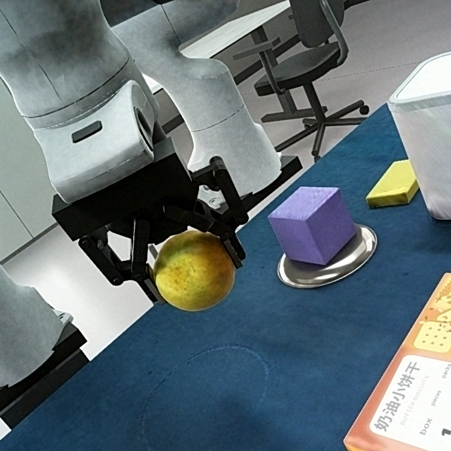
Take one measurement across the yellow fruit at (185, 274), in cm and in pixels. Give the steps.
Actual span ~ 7.0 cm
Edge pixels: (158, 288), (228, 253)
Apparent span = sqrt((228 - 158)**2 + (288 - 253)**2) = 78 px
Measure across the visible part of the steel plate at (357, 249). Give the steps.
Actual span ~ 13.5 cm
Edge pixels: (280, 280), (376, 238)
Apparent span = sqrt((376 - 280)**2 + (280 - 238)**2) = 105 px
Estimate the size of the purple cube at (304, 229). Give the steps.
Actual span ~ 9.9 cm
Edge pixels: (279, 241), (348, 209)
Apparent span = sqrt((348 - 279)**2 + (241 - 209)**2) = 76 px
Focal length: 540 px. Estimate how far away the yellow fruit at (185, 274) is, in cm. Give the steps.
Distance from the camera = focal length * actual span / apparent span = 540 * 7.0 / 78 = 48.5 cm
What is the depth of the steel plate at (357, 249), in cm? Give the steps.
Distance from the camera = focal length * actual span / apparent span = 540 * 13.5 / 105 = 69.4 cm
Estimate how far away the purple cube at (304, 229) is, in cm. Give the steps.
Distance from the camera = focal length * actual span / apparent span = 540 * 9.9 / 76 = 70.3 cm
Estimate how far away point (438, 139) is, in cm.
59.9
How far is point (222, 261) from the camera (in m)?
0.470
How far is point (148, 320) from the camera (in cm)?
78.7
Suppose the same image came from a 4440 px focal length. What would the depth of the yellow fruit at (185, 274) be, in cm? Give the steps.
Distance from the camera = focal length * actual span / apparent span = 4440 * 7.0 / 78 = 398.5 cm
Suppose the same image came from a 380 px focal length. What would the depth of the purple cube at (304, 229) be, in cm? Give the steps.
Distance from the camera = focal length * actual span / apparent span = 380 * 9.9 / 76 = 49.5 cm
